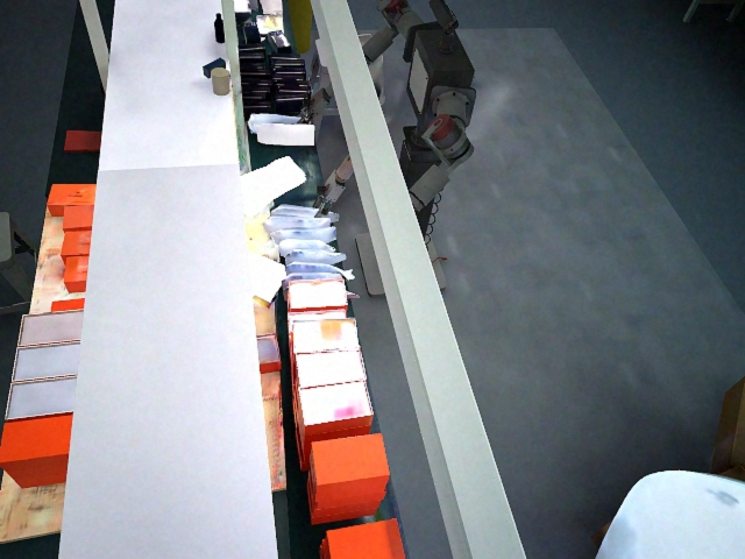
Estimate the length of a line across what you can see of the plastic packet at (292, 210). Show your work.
True size ≈ 15.2 cm
Edges: (276, 209), (316, 212)
Size in pixels = √((316 - 276)² + (212 - 209)²) = 40 px
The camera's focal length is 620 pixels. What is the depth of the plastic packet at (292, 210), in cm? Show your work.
Distance = focal length × true size / size in pixels = 620 × 15.2 / 40 = 235.6 cm
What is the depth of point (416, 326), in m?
0.808
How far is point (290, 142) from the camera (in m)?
2.673
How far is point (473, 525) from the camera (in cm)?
65.8
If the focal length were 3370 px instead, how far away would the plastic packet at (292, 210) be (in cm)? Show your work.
Distance = focal length × true size / size in pixels = 3370 × 15.2 / 40 = 1280.6 cm
